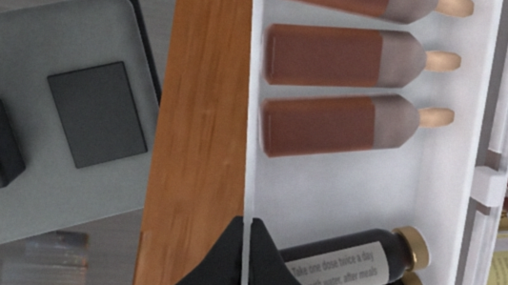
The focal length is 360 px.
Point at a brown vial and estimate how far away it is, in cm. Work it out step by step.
Position in the image: (332, 46)
Edge pixels: (359, 87), (362, 28)
Span in the image = √((362 - 359)² + (87 - 28)²) = 59 px
Physical span ≈ 1.7 cm
Depth = focal length × physical span / span in the image = 360 × 1.7 / 59 = 10.4 cm
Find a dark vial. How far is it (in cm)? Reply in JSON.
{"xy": [338, 258], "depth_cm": 11.3}
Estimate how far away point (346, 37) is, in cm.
10.1
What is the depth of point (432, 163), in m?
0.126
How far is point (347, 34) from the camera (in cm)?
10.1
